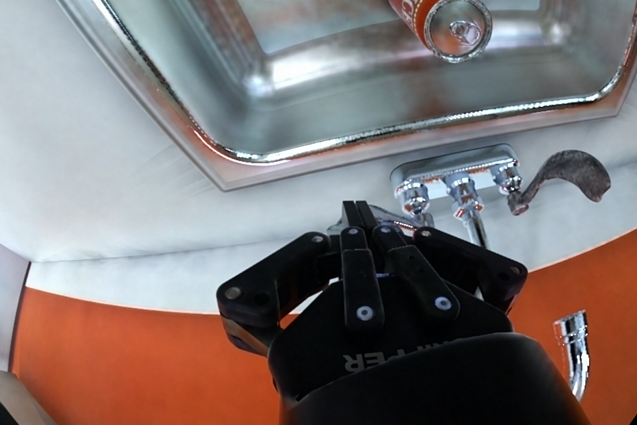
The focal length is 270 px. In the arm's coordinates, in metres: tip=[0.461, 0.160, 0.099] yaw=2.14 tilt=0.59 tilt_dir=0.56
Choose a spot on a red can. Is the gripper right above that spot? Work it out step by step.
Red can: pixel (448, 6)
Spot straight below the gripper: (335, 79)
Gap right in the picture ≈ 0.063 m
Gap up in the picture ≈ 0.109 m
Picture right, in the arm's axes = (cos(yaw), sin(yaw)) = (cos(2.14), sin(2.14)) = (-0.539, 0.842)
Picture up, in the arm's axes = (-sin(yaw), cos(yaw)) = (-0.842, -0.539)
Move = gap right × picture right + gap up × picture up = 0.063 × (-0.539, 0.842) + 0.109 × (-0.842, -0.539) = (-0.126, -0.006) m
Goal = tip + move = (0.461, 0.160) + (-0.126, -0.006) = (0.335, 0.154) m
Length of the move = √((-0.126)² + (-0.006)²) = 0.126 m
Lined up (within 0.02 m)? 0.126 ≥ 0.02, so no
